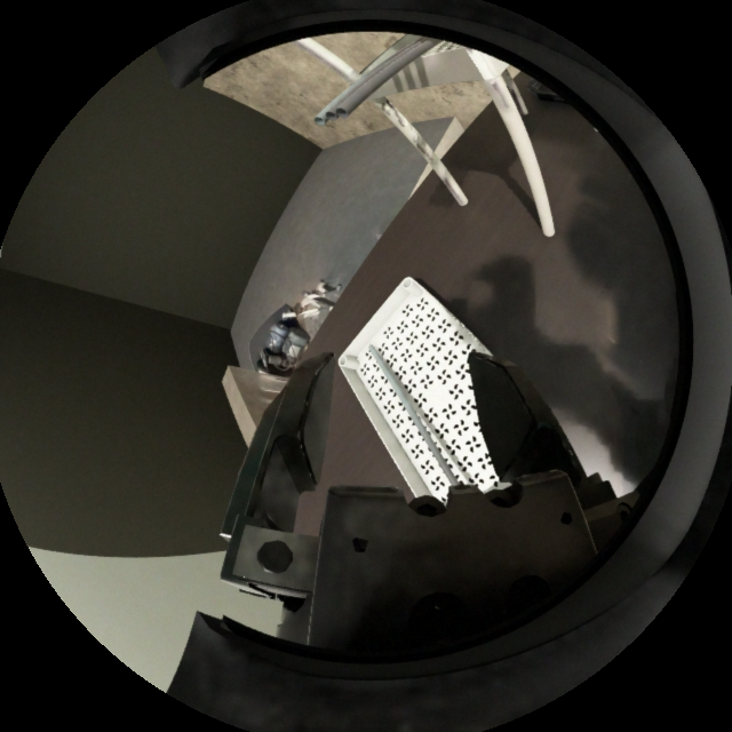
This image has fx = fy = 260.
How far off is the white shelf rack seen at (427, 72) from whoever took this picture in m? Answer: 0.118
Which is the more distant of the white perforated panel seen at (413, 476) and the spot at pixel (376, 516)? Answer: white perforated panel seen at (413, 476)
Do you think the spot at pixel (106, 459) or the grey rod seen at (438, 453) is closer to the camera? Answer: grey rod seen at (438, 453)
